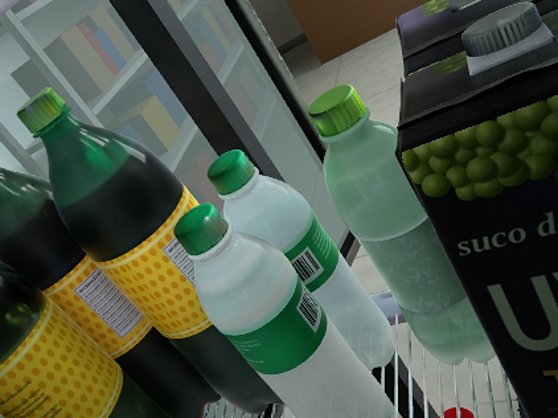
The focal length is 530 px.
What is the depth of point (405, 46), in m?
0.267
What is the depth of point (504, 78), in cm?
17.7
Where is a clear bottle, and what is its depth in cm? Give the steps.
Location: (327, 401)
Edges: (256, 372), (327, 315)
Size in pixels = sqrt((327 - 256)**2 + (372 - 315)**2) = 91 px
Actual size ~ 6.0 cm
Distance = focal length * actual size / size in pixels = 530 * 6.0 / 91 = 34.9 cm
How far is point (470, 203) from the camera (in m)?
0.182
